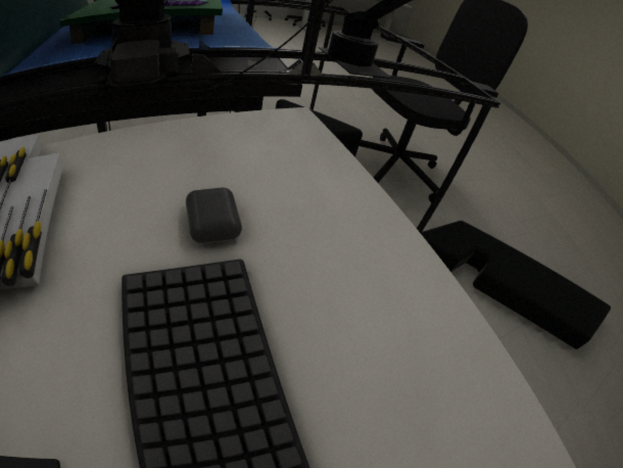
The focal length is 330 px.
How far away from the viewer does the board seen at x=81, y=25 sit?
=> ~24.4 inches
Farther one, point x=513, y=278 or the dark grey rounded block seen at x=204, y=226?
=> point x=513, y=278
distance from camera to the keyboard seen at x=181, y=399?
=> ~8.2 inches
Where along the depth axis is point x=205, y=380, counting from the camera?
=> ~8.6 inches
Let me know the depth of point x=349, y=215.
=> ~15.9 inches
